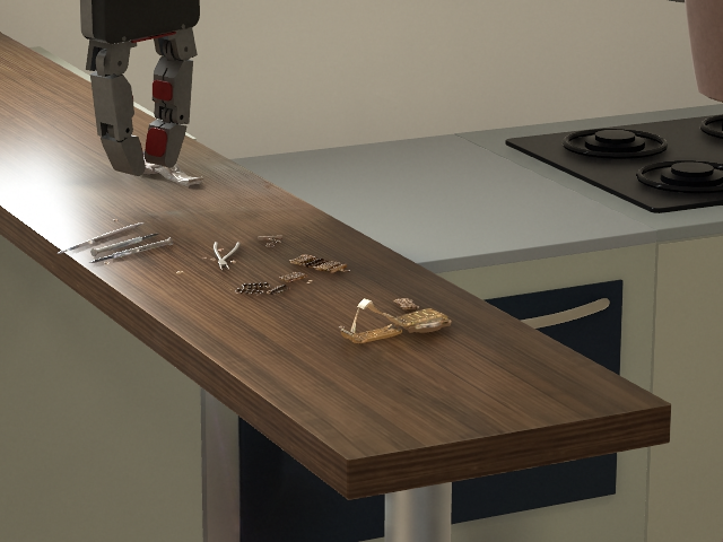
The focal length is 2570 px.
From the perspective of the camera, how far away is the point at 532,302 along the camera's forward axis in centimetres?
360.9

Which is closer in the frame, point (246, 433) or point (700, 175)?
point (246, 433)

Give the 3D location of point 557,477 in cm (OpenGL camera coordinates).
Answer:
(28.3, -29.8, -370.8)

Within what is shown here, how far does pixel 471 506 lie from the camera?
365.7 centimetres

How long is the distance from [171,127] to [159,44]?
0.093 meters

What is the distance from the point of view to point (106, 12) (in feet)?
9.080

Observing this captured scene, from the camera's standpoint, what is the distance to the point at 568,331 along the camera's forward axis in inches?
143.65

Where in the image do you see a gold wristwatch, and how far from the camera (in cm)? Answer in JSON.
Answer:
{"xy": [421, 325], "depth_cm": 243.5}

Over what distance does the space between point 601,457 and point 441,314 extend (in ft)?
4.372

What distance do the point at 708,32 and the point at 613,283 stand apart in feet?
3.944

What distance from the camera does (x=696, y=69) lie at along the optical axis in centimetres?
251.8

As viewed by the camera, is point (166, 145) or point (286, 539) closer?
point (166, 145)

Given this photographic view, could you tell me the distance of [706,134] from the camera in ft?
13.740

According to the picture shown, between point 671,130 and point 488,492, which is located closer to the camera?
point 488,492

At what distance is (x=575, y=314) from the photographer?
3.605 metres

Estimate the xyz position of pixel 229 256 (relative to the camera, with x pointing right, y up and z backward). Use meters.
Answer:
(-0.137, 0.015, -2.673)

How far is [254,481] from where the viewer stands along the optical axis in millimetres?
3491

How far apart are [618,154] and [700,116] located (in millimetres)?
335
